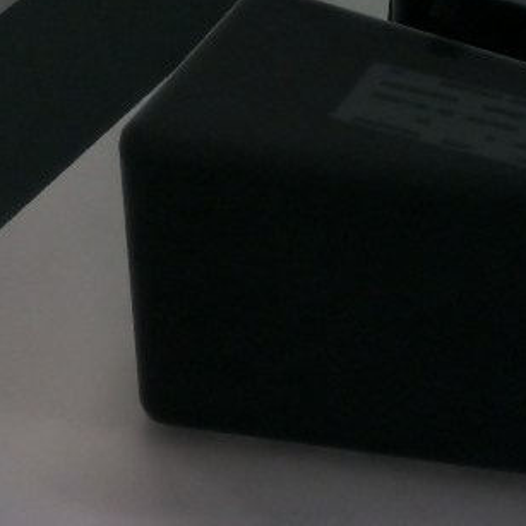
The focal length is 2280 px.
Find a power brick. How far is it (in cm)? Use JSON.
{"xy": [425, 172], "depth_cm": 30.0}
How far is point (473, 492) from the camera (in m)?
0.328
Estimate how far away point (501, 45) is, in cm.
34.2
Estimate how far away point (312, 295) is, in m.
0.314
